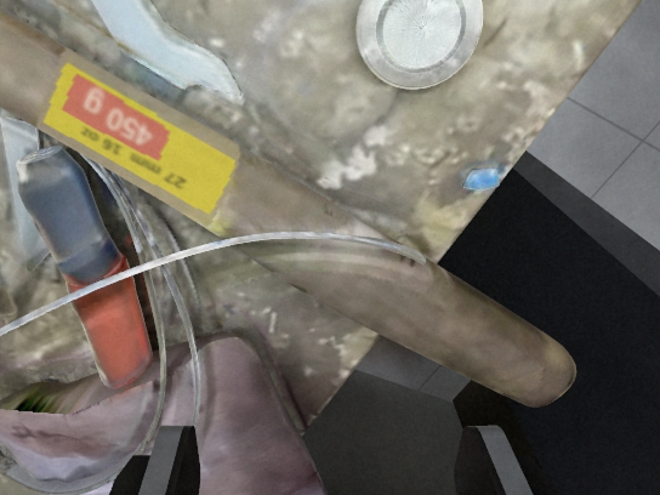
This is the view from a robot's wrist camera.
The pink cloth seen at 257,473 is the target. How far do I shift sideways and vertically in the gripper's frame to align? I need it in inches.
left by 1.0 and down by 4.3
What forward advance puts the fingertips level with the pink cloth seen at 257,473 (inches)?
2.6
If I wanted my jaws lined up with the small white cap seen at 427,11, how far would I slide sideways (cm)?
right by 3.3
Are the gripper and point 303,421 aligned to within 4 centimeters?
No
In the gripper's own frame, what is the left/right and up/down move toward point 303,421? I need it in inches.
left by 0.1 and down by 4.0
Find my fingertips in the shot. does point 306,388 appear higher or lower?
Higher
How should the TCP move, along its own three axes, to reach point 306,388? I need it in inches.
left by 0.1, down by 3.1 and forward by 3.4
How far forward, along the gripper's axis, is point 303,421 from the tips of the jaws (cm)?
8.7
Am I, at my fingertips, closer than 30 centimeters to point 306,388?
Yes
